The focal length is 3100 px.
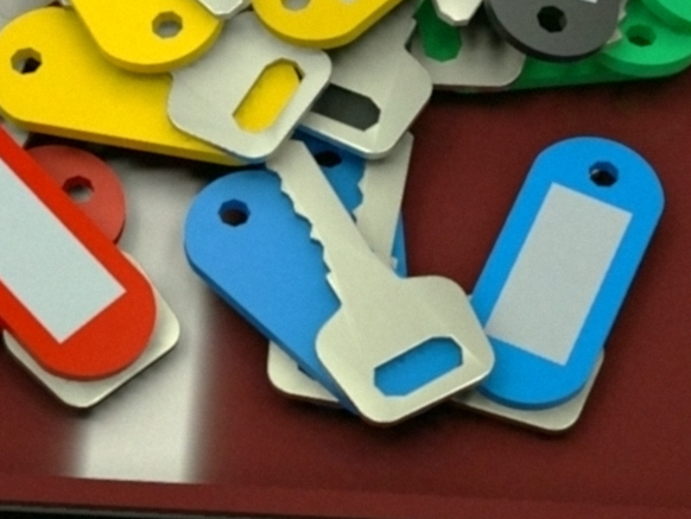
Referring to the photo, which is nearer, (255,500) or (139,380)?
(255,500)

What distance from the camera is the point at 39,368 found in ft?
1.531

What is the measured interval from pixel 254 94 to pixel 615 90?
0.062m

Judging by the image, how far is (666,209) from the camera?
0.494 m

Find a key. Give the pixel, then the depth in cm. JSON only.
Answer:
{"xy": [296, 259], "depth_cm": 47.4}

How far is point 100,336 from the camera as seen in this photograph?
18.41 inches

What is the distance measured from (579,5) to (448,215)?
0.129ft

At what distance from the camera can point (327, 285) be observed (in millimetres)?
473

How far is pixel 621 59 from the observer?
493mm

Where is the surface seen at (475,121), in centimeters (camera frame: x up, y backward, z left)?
(2.2, -50.1, -2.1)

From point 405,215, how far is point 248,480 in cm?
5.3

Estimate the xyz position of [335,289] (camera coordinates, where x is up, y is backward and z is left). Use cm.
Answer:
(-0.4, -47.0, 0.2)

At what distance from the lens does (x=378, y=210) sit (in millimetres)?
483

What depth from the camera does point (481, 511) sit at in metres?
0.436

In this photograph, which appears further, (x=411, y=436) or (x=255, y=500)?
(x=411, y=436)

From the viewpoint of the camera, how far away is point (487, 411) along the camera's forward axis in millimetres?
470

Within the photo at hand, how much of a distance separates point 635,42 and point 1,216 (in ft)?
0.356
